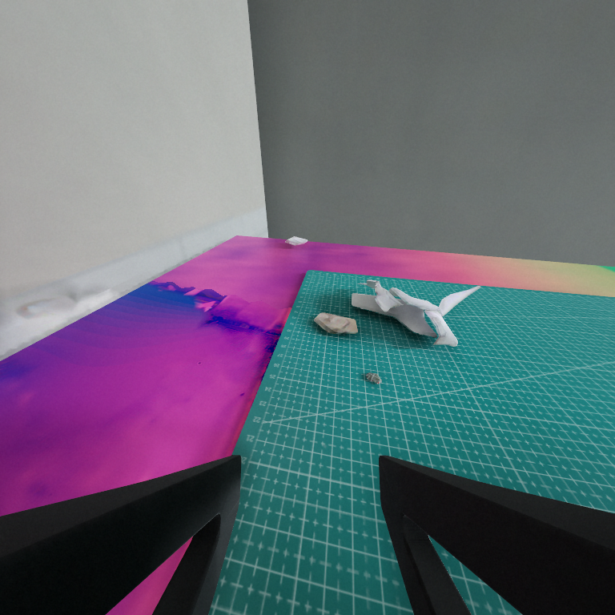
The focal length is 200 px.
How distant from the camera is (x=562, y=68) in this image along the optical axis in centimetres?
42.6

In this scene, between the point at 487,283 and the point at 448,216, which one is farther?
the point at 448,216

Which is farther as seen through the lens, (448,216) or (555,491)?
(448,216)

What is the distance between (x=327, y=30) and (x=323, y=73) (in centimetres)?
6.5

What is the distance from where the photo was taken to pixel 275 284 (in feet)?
0.886

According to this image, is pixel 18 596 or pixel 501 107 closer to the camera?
pixel 18 596

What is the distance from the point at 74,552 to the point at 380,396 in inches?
5.42

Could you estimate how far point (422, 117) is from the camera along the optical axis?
19.78 inches

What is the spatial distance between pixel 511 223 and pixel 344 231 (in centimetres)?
47.2

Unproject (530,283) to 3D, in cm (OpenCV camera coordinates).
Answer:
(31.3, -3.4, 28.6)

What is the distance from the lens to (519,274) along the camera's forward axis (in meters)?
0.311

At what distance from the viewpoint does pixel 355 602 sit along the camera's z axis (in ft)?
0.226

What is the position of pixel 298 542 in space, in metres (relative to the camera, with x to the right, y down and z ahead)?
(-0.004, 0.092, 0.079)

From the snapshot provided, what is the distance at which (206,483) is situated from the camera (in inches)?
1.67

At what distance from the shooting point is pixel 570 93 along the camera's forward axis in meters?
0.441

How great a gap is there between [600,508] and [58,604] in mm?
178

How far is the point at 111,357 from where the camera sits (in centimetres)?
16.2
